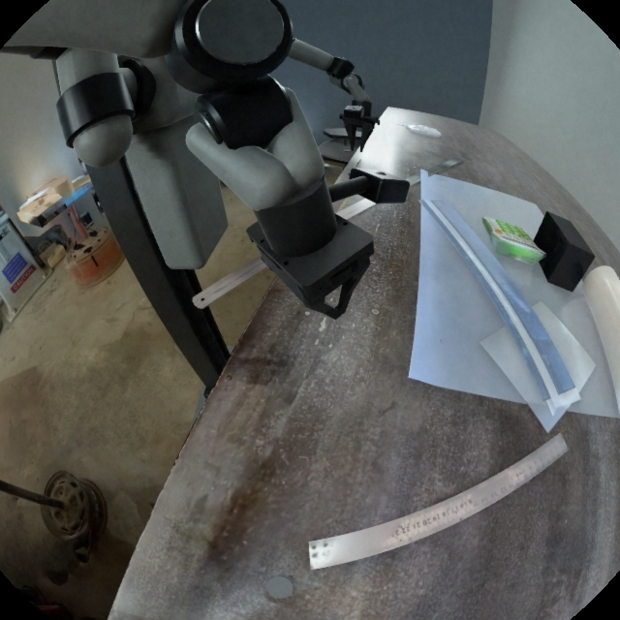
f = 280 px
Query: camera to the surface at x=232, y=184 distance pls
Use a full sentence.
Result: The surface at x=232, y=184 lies at roughly 162 millimetres from the camera.
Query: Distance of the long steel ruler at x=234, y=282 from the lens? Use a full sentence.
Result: The long steel ruler at x=234, y=282 lies at roughly 390 millimetres from the camera.
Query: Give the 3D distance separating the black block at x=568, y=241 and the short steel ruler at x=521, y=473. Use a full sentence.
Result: The black block at x=568, y=241 and the short steel ruler at x=521, y=473 are 375 millimetres apart.
